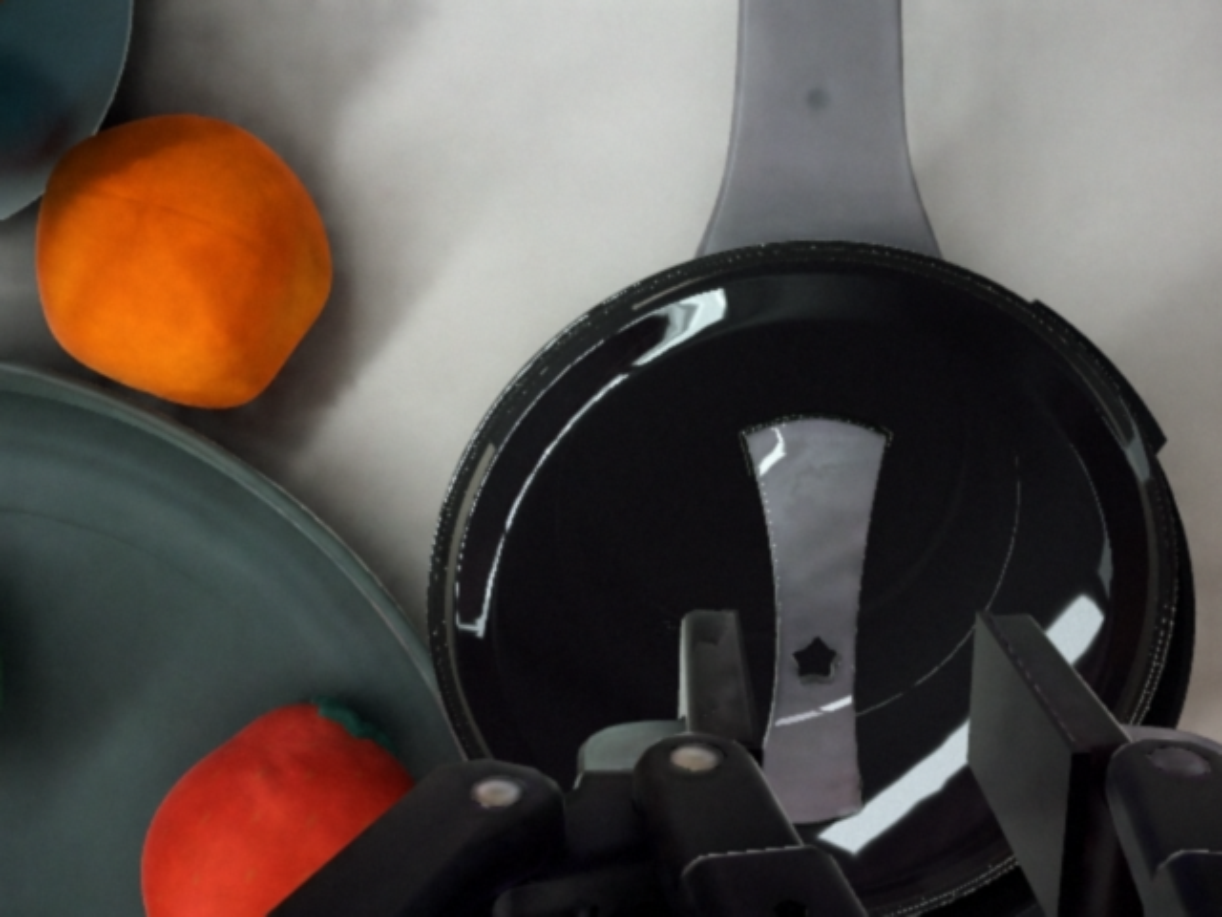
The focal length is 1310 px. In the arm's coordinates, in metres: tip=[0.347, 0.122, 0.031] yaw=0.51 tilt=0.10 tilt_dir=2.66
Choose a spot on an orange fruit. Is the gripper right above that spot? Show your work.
Orange fruit: pixel (207, 213)
Where the gripper would land: (842, 650)
Gap right in the image ≈ -0.108 m
Gap up in the image ≈ 0.058 m
Image right, in the arm's axes = (cos(yaw), sin(yaw)) = (cos(0.51), sin(0.51)) = (0.873, 0.488)
Image up, in the arm's axes = (-sin(yaw), cos(yaw)) = (-0.488, 0.873)
Move = gap right × image right + gap up × image up = -0.108 × (0.873, 0.488) + 0.058 × (-0.488, 0.873) = (-0.123, -0.002) m
Target = tip + move = (0.347, 0.122) + (-0.123, -0.002) = (0.224, 0.120) m
Distance to move = √((-0.123)² + (-0.002)²) = 0.123 m
Lined up (within 0.02 m)? 0.123 ≥ 0.02, so no
